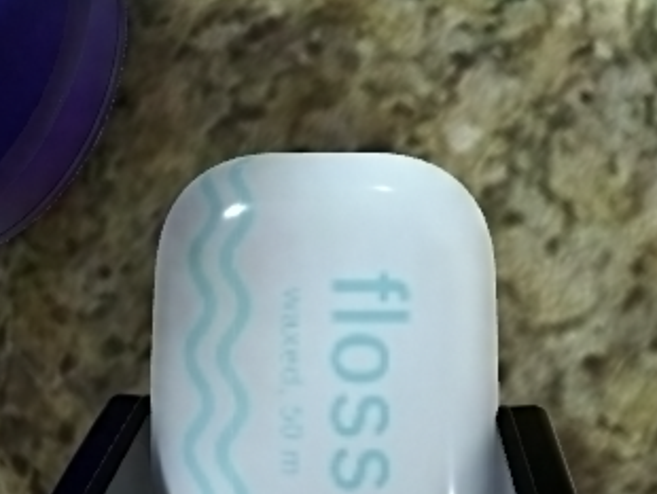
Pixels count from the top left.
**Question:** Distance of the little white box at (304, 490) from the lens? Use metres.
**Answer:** Around 0.072 meters.

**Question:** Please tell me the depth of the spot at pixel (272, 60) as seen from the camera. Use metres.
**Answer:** Around 0.159 meters.

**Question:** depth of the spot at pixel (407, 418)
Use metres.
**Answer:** Around 0.073 meters.

